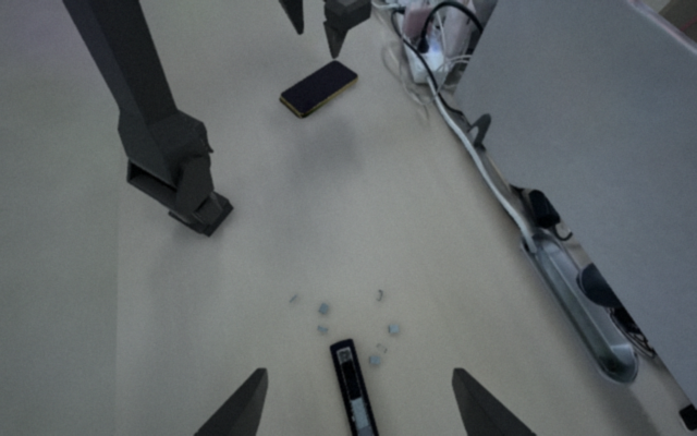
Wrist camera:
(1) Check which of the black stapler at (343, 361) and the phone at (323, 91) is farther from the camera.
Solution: the phone
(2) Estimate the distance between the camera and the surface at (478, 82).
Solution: 44.1 cm
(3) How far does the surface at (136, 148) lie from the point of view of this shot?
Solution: 28.0 cm
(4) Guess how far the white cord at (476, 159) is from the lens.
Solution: 47.4 cm
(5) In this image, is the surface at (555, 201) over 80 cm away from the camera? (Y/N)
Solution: N
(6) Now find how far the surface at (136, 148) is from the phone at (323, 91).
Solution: 35.2 cm
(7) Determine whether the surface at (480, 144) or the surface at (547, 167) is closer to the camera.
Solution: the surface at (547, 167)
